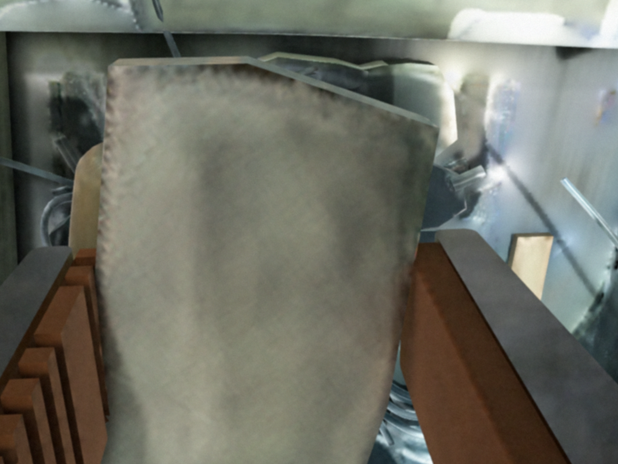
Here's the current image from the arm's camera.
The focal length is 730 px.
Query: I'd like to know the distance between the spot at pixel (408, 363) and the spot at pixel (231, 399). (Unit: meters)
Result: 0.017m
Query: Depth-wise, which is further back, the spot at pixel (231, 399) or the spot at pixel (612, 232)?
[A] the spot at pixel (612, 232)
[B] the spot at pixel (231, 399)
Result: [A] the spot at pixel (612, 232)
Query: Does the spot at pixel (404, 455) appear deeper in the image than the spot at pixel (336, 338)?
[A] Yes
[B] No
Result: [A] Yes
